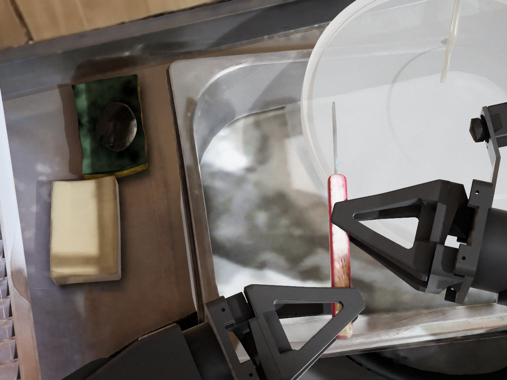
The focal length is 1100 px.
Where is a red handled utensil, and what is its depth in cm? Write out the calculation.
Location: (337, 263)
Opposite edges: (327, 195), (347, 194)
Size in pixels = sqrt((347 - 327)**2 + (195 - 194)**2) = 20 px
True size ~ 1.4 cm
Depth = focal length * true size / size in pixels = 1100 * 1.4 / 20 = 77.0 cm
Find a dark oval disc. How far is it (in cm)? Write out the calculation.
Location: (113, 133)
Opposite edges: (106, 147), (127, 106)
Size in pixels = sqrt((127 - 106)**2 + (147 - 106)**2) = 46 px
True size ~ 4.6 cm
Depth = focal length * true size / size in pixels = 1100 * 4.6 / 46 = 110.0 cm
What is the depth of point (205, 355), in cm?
71.8
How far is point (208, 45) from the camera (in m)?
1.11
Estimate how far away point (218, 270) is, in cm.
94.8
